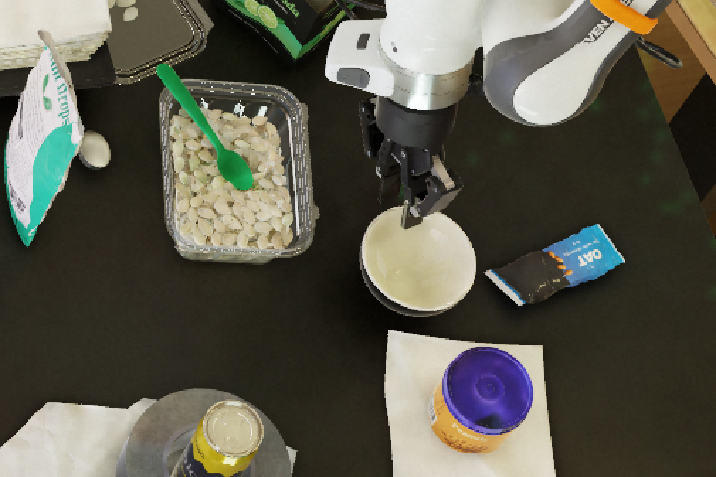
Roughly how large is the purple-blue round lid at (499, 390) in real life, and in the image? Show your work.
Actual size ≈ 8.8 cm
Edge pixels: (442, 390), (533, 390)
Apparent size = 533 − 442 = 91 px
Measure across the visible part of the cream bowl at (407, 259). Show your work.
Actual size ≈ 11.5 cm
Edge pixels: (360, 252), (474, 273)
Apparent size = √((474 − 360)² + (273 − 252)²) = 116 px
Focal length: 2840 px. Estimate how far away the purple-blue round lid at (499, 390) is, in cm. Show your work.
Distance = focal length × actual size ÷ apparent size = 2840 × 8.8 ÷ 91 = 274.6 cm
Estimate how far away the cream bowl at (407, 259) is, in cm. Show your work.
Distance = focal length × actual size ÷ apparent size = 2840 × 11.5 ÷ 116 = 281.6 cm
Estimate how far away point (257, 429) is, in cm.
251.3
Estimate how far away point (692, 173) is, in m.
3.14
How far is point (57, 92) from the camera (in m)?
2.60
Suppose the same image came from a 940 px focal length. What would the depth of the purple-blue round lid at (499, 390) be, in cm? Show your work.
Distance = focal length × actual size ÷ apparent size = 940 × 8.8 ÷ 91 = 90.9 cm
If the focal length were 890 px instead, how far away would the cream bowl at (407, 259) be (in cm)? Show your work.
Distance = focal length × actual size ÷ apparent size = 890 × 11.5 ÷ 116 = 88.2 cm
